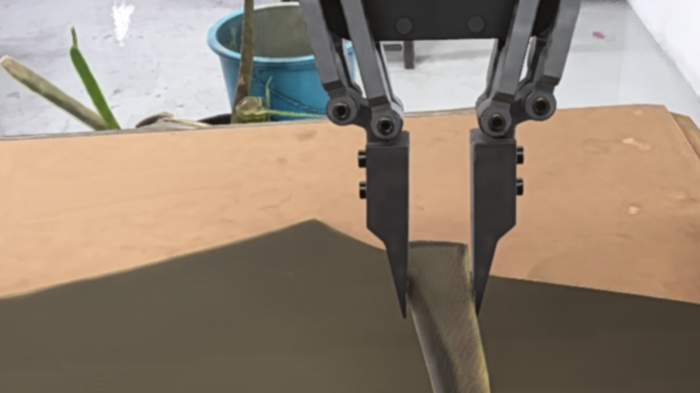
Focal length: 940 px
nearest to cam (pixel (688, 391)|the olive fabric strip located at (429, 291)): olive fabric strip located at (429, 291)
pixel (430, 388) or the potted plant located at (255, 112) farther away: potted plant located at (255, 112)
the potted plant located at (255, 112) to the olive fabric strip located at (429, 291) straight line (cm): 156.1
